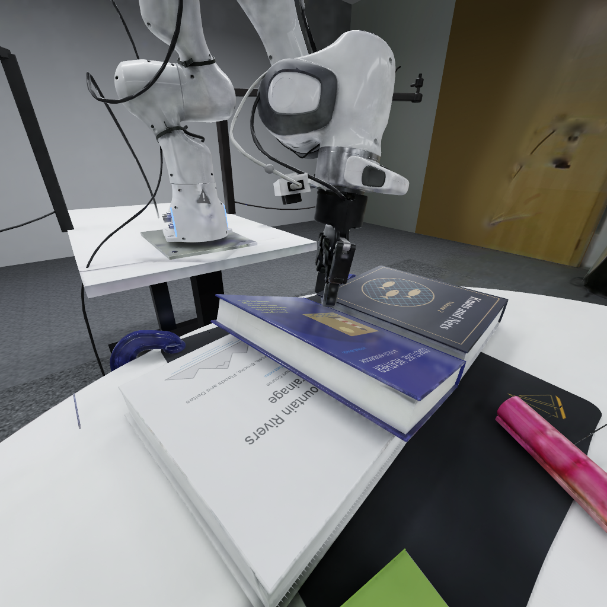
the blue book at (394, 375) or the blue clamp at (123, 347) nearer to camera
the blue book

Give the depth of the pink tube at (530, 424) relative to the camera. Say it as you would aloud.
two hundred seventy-seven millimetres

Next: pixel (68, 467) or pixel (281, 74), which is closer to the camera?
pixel (68, 467)

